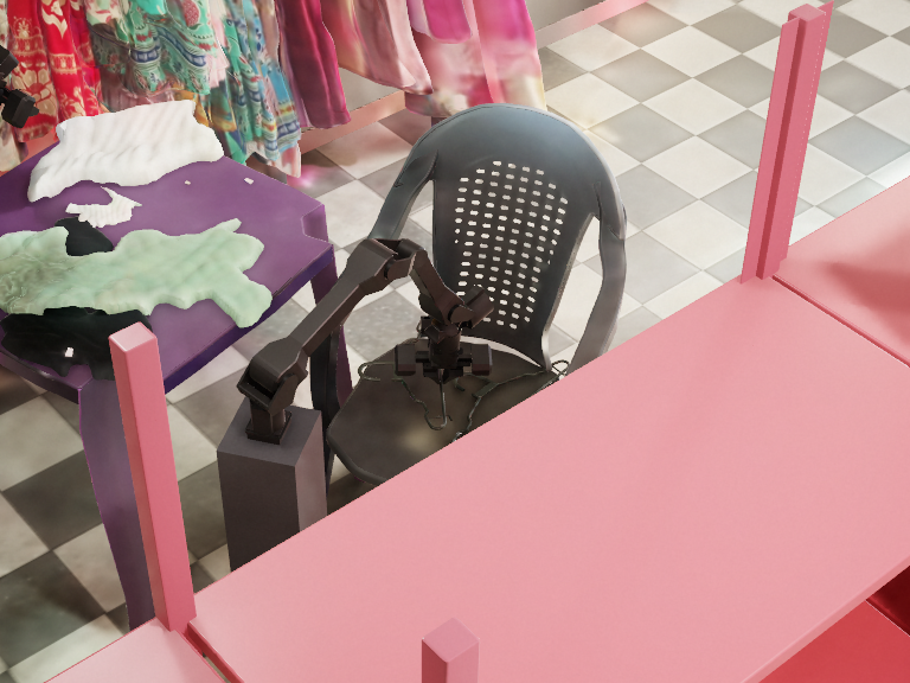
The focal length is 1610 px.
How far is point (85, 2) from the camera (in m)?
3.335
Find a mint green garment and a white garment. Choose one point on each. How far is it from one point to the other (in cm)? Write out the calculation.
Mint green garment: pixel (200, 257), depth ~ 308.6 cm
White garment: pixel (174, 134), depth ~ 336.1 cm
Offset in the image plane ~ 28.8 cm
Depth offset = 336.1 - 308.6 = 27.5 cm
Straight-line distance = sqrt(offset in the image plane**2 + depth offset**2) = sqrt(28.8**2 + 27.5**2) = 39.8 cm
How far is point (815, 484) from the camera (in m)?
1.819
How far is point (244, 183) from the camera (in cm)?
330.7
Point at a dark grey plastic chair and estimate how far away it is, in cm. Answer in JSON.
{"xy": [475, 128], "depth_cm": 327.5}
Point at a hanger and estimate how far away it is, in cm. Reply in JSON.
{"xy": [397, 378], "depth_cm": 317.2}
